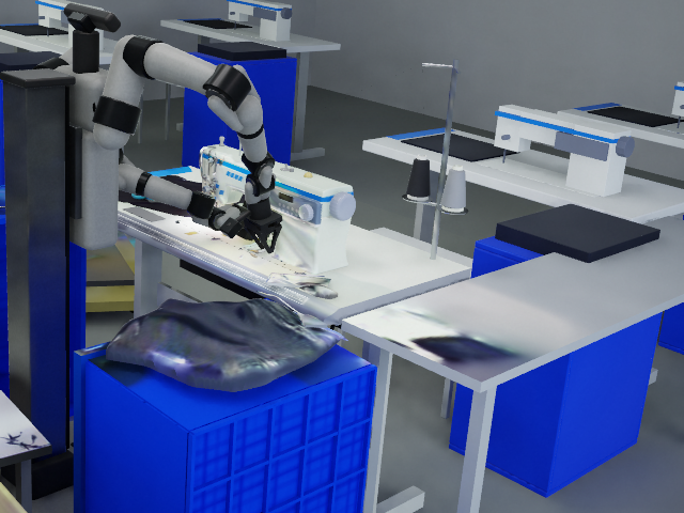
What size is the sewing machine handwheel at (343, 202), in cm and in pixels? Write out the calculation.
Physical span ≈ 7.2 cm
Endpoints: (337, 220), (347, 192)
Span in the image = √((347 - 337)² + (220 - 192)²) = 30 px
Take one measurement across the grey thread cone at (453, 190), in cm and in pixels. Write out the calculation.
Physical span ≈ 12.1 cm
Endpoints: (453, 164), (453, 211)
Span in the image = 211 - 164 = 47 px
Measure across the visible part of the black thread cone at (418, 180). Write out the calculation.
Physical span ≈ 12.0 cm
Endpoints: (418, 155), (418, 200)
Span in the image = 200 - 155 = 45 px
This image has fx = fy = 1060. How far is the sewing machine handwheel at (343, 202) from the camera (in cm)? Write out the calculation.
Distance = focal length × physical span / span in the image = 1060 × 7.2 / 30 = 254.4 cm
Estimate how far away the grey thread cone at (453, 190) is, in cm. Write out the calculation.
Distance = focal length × physical span / span in the image = 1060 × 12.1 / 47 = 272.9 cm
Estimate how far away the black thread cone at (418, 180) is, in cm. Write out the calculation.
Distance = focal length × physical span / span in the image = 1060 × 12.0 / 45 = 282.7 cm
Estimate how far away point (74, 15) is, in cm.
238.3
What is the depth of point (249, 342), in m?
2.258
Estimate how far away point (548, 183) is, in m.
3.762
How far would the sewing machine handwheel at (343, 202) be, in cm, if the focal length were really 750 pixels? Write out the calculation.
Distance = focal length × physical span / span in the image = 750 × 7.2 / 30 = 180.0 cm
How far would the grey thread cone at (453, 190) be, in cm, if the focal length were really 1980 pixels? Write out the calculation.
Distance = focal length × physical span / span in the image = 1980 × 12.1 / 47 = 509.7 cm
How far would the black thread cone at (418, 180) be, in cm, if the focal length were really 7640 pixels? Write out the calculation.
Distance = focal length × physical span / span in the image = 7640 × 12.0 / 45 = 2037.3 cm
